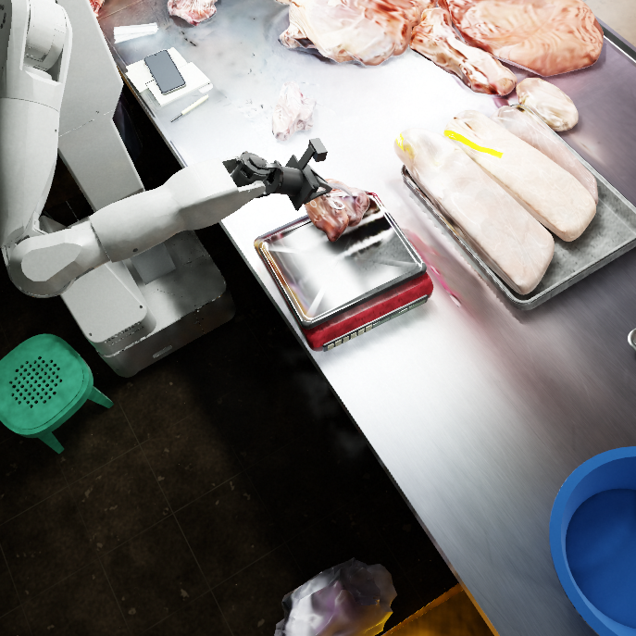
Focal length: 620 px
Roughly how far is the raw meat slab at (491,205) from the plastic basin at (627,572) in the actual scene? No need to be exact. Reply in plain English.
Measured point to point, the raw meat slab at (491,205) and the plastic basin at (627,572) are 0.8 metres apart.
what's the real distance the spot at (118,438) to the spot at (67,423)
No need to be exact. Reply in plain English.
As the crow flies, the spot at (118,438) to the spot at (67,423) is 0.2 metres.
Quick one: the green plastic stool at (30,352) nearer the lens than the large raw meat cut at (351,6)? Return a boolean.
False
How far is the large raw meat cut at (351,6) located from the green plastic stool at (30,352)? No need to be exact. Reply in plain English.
The distance separating the large raw meat cut at (351,6) and the green plastic stool at (30,352) is roughly 1.5 metres.
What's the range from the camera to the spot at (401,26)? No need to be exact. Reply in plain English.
The spot at (401,26) is at a depth of 1.7 metres.
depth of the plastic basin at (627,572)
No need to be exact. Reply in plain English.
The plastic basin at (627,572) lies at roughly 1.2 metres from the camera.
